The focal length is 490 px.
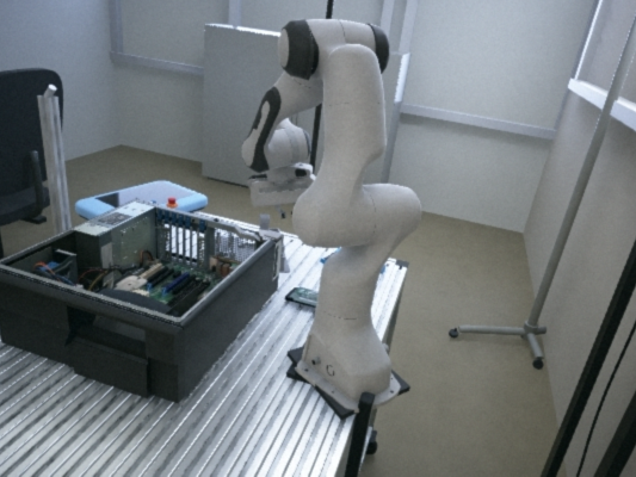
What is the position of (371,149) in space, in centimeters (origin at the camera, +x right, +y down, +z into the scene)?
(9.3, -15.3, 83.6)

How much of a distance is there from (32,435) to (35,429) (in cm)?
1.2

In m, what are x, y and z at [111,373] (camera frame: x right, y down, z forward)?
(-0.371, 0.244, 0.895)

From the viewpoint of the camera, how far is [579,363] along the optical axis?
202.0 cm

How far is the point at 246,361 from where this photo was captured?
1.029 metres

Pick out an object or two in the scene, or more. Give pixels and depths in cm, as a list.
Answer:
- green graphics card (302, 298): 124.5 cm
- grey stand (586, 173): 223.1 cm

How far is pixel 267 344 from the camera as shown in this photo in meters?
1.091

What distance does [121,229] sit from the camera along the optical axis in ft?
3.841

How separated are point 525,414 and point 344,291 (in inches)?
65.70

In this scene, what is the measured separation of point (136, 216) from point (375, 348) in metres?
0.674

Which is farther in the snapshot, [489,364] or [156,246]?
[489,364]

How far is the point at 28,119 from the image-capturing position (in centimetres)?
223.6

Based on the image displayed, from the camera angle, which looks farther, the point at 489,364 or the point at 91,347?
the point at 489,364

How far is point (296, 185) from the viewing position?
1399 millimetres

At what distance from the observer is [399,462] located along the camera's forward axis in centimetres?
184.1

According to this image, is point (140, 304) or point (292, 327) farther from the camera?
point (292, 327)

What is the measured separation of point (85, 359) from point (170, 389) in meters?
0.168

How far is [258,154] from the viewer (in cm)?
121.4
